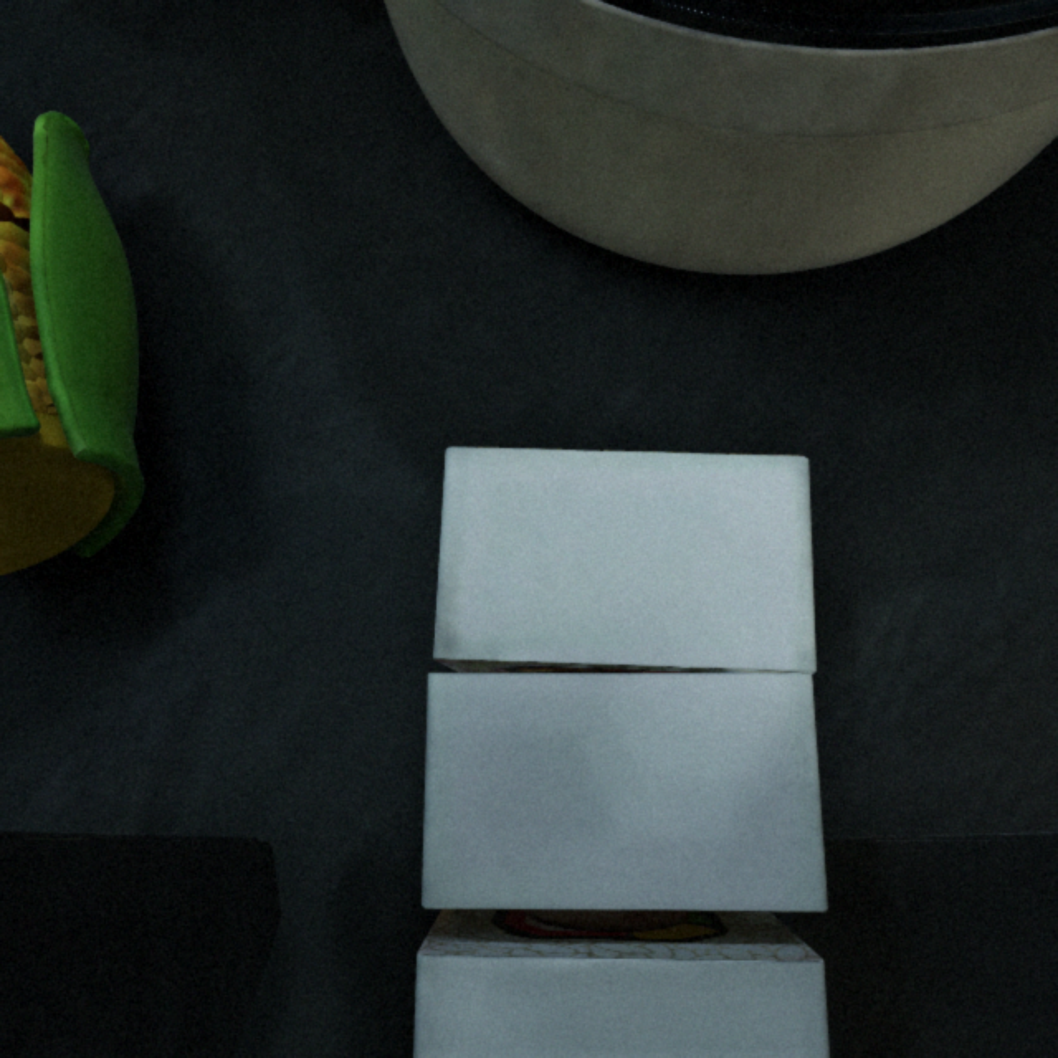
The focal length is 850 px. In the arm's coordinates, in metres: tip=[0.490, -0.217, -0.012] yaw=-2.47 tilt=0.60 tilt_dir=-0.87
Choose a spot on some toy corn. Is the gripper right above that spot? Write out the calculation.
Toy corn: pixel (76, 366)
Going straight down, the gripper lands at: (538, 855)
Error right in the picture ≈ -0.052 m
Error up in the picture ≈ 0.057 m
Picture right, in the arm's axes = (cos(yaw), sin(yaw)) = (cos(-2.47), sin(-2.47)) = (-0.783, -0.622)
Picture up, in the arm's axes = (-sin(yaw), cos(yaw)) = (0.622, -0.783)
Move = error right * picture right + error up * picture up = -0.052 * (-0.783, -0.622) + 0.057 * (0.622, -0.783) = (0.076, -0.012) m
New position = tip + move = (0.490, -0.217) + (0.076, -0.012) = (0.566, -0.229) m
Length of the move = sqrt(0.076^2 + (-0.012)^2) = 0.077 m
Lined up (within 0.02 m)? 0.077 >= 0.02, so no
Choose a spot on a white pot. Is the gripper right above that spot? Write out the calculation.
White pot: pixel (599, 128)
Going straight down, the gripper lands at: (538, 855)
Error right in the picture ≈ 0.008 m
Error up in the picture ≈ 0.081 m
Picture right, in the arm's axes = (cos(yaw), sin(yaw)) = (cos(-2.47), sin(-2.47)) = (-0.783, -0.622)
Picture up, in the arm's axes = (-sin(yaw), cos(yaw)) = (0.622, -0.783)
Move = error right * picture right + error up * picture up = 0.008 * (-0.783, -0.622) + 0.081 * (0.622, -0.783) = (0.044, -0.068) m
New position = tip + move = (0.490, -0.217) + (0.044, -0.068) = (0.534, -0.285) m
Length of the move = sqrt(0.044^2 + (-0.068)^2) = 0.081 m
Lined up (within 0.02 m)? 0.081 >= 0.02, so no
